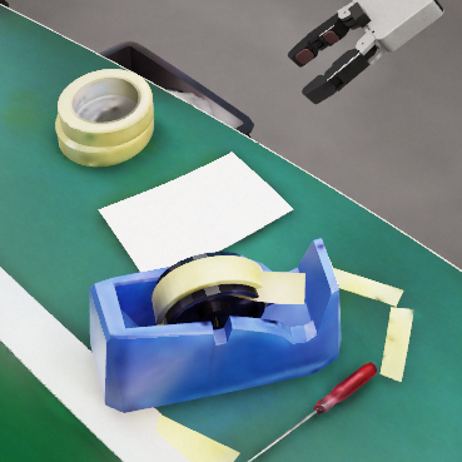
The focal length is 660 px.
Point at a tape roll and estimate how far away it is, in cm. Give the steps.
Location: (118, 78)
Edge pixels: (59, 117), (152, 99)
Apparent span = √((152 − 59)² + (117 − 99)²) = 95 px
Physical span ≈ 9.7 cm
Depth = focal length × physical span / apparent span = 660 × 9.7 / 95 = 67.4 cm
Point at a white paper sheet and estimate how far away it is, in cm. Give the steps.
Location: (193, 225)
Edge pixels: (122, 246), (266, 183)
Apparent span = √((266 − 122)² + (246 − 183)²) = 157 px
Physical span ≈ 15.5 cm
Depth = focal length × physical span / apparent span = 660 × 15.5 / 157 = 65.2 cm
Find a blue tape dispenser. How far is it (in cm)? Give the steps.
Location: (147, 367)
Edge pixels: (92, 350), (339, 301)
Apparent span = √((339 − 92)² + (350 − 301)²) = 252 px
Physical span ≈ 18.0 cm
Depth = focal length × physical span / apparent span = 660 × 18.0 / 252 = 47.1 cm
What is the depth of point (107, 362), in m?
0.45
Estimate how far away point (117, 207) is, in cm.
62.6
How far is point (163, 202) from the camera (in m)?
0.63
